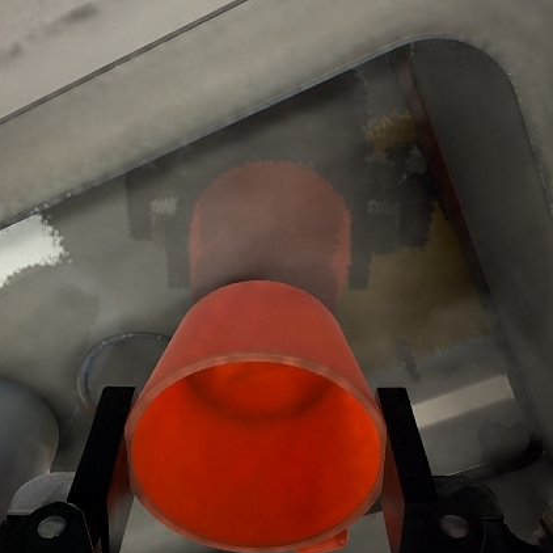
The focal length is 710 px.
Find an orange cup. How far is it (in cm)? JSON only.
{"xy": [264, 379], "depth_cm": 18.8}
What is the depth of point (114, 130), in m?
0.11
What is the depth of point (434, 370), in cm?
20.7
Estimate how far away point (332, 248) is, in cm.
18.9
